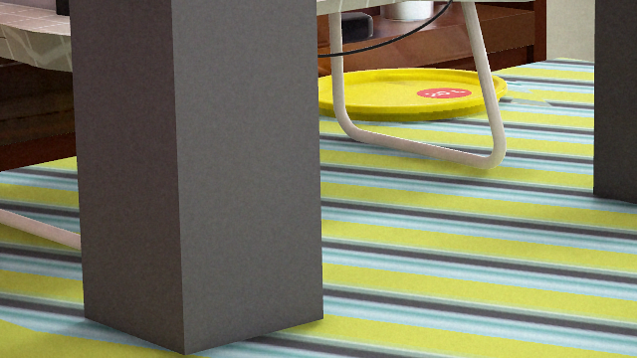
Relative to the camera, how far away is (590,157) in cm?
228.7

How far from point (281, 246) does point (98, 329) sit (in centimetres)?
16.8

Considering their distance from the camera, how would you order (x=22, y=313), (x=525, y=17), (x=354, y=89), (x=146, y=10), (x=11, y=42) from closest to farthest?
(x=146, y=10)
(x=22, y=313)
(x=11, y=42)
(x=354, y=89)
(x=525, y=17)

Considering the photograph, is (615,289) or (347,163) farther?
(347,163)

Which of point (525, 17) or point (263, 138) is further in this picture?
point (525, 17)

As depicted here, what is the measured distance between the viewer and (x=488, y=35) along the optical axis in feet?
9.538

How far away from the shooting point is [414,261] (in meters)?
1.892

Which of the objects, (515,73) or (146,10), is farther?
(515,73)

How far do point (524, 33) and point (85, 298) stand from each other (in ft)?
4.436

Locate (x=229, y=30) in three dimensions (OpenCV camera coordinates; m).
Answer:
(-0.068, -0.114, 1.608)

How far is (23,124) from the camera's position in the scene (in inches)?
94.07

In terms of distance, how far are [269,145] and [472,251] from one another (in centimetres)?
33.6

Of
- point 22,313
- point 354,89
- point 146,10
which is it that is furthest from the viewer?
point 354,89

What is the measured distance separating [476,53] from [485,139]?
0.224 m

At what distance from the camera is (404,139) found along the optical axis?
233.2 centimetres

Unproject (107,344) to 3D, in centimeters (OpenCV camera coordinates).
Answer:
(-16.7, 13.1, 167.0)

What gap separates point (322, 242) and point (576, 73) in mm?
907

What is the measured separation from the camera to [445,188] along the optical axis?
7.092 ft

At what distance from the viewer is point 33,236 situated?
79.07 inches

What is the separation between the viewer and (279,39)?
64.60 inches

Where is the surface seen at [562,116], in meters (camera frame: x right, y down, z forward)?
(0.290, -0.074, 2.504)

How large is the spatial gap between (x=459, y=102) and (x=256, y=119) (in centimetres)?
88.7

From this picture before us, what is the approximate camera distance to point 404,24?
2.872 meters
